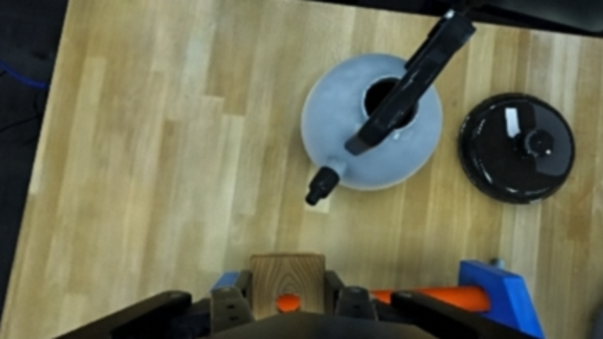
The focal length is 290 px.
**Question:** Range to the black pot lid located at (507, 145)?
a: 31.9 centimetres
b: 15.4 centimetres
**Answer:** a: 31.9 centimetres

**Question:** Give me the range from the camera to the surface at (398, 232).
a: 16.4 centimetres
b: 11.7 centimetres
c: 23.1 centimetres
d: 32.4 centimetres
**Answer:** d: 32.4 centimetres

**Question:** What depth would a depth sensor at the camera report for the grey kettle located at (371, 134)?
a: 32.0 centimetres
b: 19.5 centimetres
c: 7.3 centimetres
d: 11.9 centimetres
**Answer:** b: 19.5 centimetres

